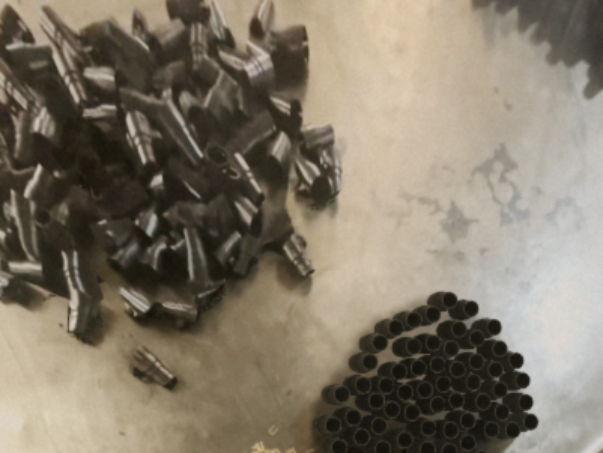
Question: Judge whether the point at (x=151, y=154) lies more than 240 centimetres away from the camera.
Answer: no

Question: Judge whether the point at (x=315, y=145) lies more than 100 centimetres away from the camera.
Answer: yes

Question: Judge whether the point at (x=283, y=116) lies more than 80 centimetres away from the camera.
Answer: yes

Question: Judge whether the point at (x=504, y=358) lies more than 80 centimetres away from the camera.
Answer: yes

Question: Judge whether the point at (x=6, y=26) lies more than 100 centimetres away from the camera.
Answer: yes

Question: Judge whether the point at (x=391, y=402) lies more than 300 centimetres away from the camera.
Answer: no

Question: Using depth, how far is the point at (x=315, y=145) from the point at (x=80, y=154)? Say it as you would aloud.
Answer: twenty-nine centimetres

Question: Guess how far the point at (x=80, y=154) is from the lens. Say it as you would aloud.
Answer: one hundred seventy-seven centimetres

